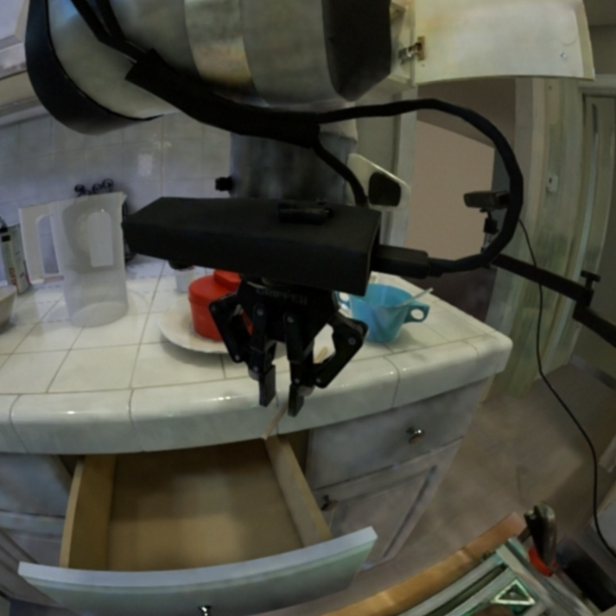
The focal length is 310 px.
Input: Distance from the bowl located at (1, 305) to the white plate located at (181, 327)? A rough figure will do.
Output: approx. 35 centimeters
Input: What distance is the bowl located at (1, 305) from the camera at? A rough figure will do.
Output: approx. 34 centimeters
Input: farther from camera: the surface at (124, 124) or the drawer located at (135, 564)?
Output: the drawer located at (135, 564)
